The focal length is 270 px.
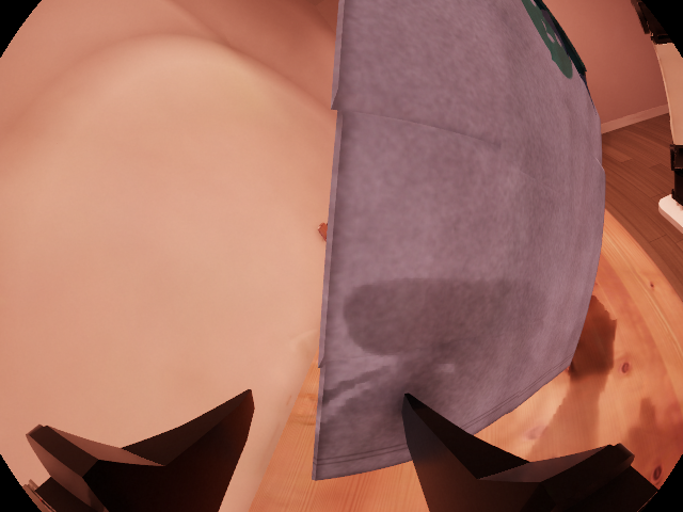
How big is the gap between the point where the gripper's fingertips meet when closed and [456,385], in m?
0.059

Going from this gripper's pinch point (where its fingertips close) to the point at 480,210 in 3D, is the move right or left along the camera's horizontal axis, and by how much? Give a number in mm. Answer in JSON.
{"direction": "right", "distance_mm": 57}

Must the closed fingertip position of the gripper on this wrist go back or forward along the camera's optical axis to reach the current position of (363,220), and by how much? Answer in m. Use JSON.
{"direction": "back", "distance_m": 0.022}

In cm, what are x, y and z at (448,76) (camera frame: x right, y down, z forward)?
(3.7, -6.2, 7.5)

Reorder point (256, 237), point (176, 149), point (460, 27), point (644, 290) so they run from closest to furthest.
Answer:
point (460, 27), point (644, 290), point (176, 149), point (256, 237)

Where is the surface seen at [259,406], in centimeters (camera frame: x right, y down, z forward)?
(-16.0, 29.6, 46.0)

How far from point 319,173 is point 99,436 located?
947 millimetres

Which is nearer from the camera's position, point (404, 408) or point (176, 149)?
point (404, 408)

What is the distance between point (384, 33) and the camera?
6.5 centimetres

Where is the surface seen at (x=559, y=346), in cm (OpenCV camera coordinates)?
(19.2, 7.9, 17.6)

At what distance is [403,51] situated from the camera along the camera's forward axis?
0.068 m

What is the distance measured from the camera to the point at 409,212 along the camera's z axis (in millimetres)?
81

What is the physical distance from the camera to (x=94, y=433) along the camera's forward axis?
0.201 meters

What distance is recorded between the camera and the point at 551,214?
0.381ft

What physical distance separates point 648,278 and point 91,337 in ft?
2.846

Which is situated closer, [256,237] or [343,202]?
[343,202]

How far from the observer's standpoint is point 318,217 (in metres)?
0.847

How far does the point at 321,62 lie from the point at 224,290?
1573 mm

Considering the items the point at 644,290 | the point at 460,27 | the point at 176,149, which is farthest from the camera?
the point at 176,149

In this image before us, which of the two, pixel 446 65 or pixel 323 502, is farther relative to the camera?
pixel 323 502

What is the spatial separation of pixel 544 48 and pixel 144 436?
0.603m

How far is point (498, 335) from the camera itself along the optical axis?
0.111m

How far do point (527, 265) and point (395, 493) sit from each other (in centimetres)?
35.3

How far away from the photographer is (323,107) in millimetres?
1174

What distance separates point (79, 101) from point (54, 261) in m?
0.304

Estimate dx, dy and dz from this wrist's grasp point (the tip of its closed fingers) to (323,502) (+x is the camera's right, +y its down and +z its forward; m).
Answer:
(-0.021, 0.312, 0.192)

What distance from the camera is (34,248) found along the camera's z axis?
0.662ft
